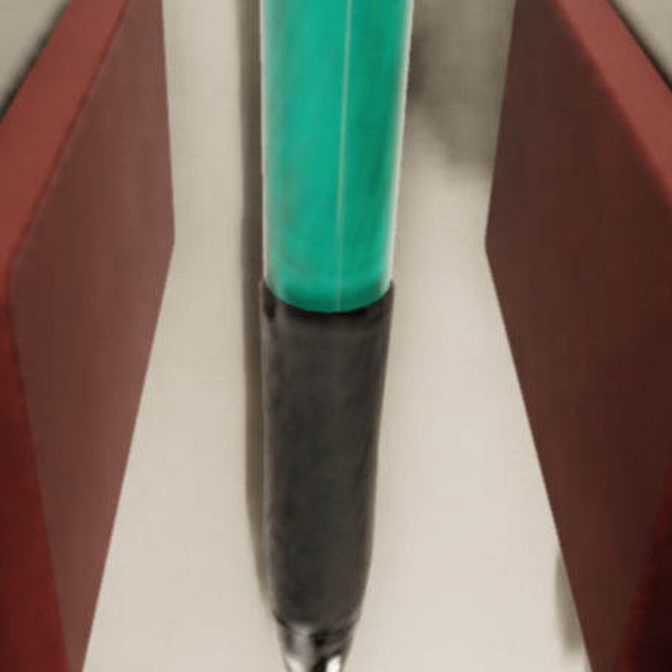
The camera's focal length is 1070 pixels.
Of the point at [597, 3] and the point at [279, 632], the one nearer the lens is the point at [597, 3].
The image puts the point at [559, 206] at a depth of 6 cm.
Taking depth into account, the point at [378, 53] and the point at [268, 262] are 2 cm apart.
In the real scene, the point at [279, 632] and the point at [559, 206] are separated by 6 cm, point to point.
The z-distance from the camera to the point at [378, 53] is 7 cm.
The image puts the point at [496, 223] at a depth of 8 cm.
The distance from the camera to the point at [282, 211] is 8 cm.
